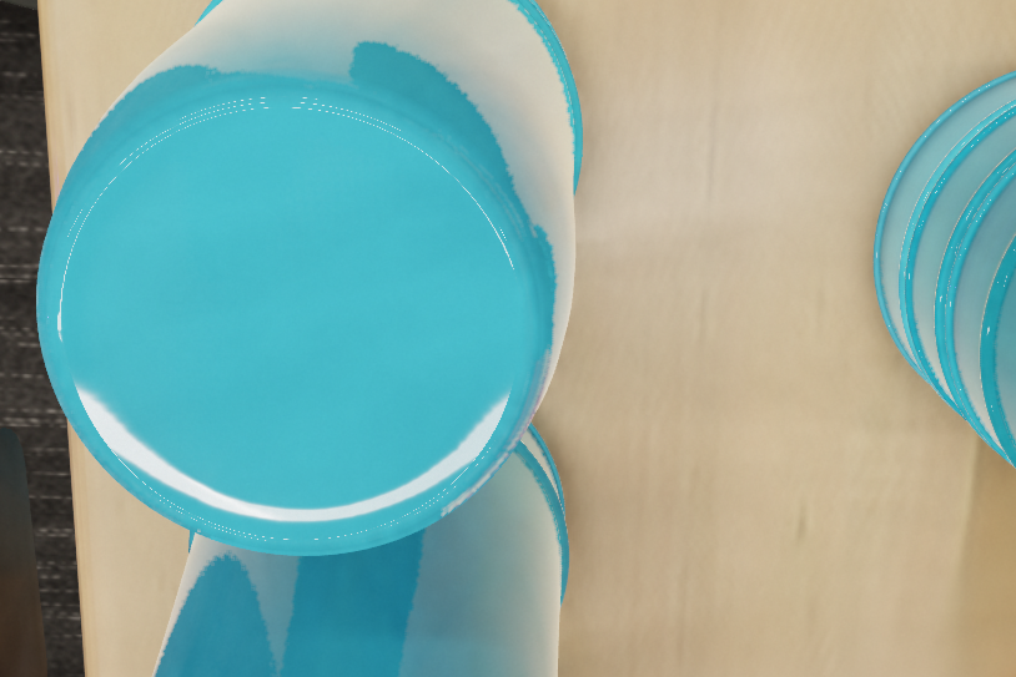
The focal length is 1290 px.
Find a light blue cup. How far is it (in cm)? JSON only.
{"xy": [411, 281], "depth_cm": 12.8}
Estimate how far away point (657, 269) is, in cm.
25.1
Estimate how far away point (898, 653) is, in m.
0.274
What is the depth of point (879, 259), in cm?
25.0
